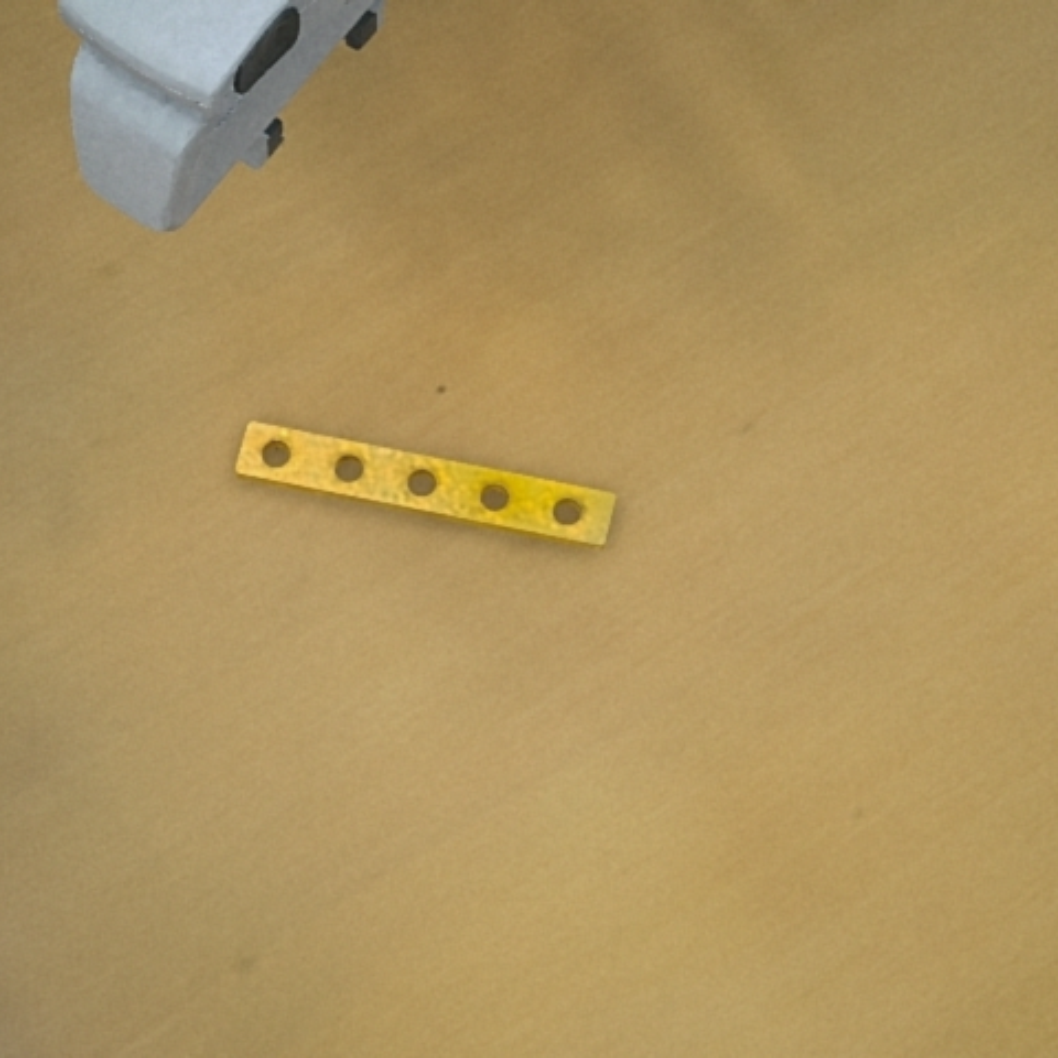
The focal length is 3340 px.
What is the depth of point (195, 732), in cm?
130.5
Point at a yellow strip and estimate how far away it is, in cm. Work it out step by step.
Position in the image: (461, 505)
Edge pixels: (240, 448), (610, 522)
Span in the image = √((610 − 240)² + (522 − 448)²) = 377 px
Physical span ≈ 15.2 cm
Distance from the camera = focal length × physical span ÷ span in the image = 3340 × 15.2 ÷ 377 = 134.7 cm
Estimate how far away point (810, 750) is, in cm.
132.7
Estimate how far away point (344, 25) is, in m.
1.16
